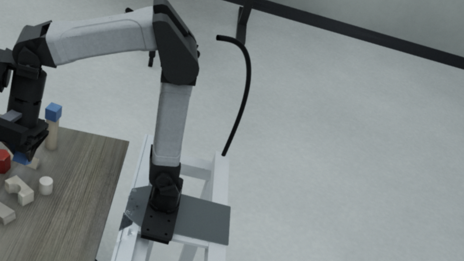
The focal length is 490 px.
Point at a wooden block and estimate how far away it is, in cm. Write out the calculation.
Location: (11, 185)
Opposite edges: (7, 179), (31, 201)
Size in the image = sqrt((31 - 7)**2 + (201 - 179)**2) = 33 px
Actual size ~ 6.9 cm
Depth = focal length * actual size / size in the image = 490 * 6.9 / 33 = 102.5 cm
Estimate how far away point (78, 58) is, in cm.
82.6
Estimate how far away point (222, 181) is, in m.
1.25
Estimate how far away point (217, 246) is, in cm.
108.3
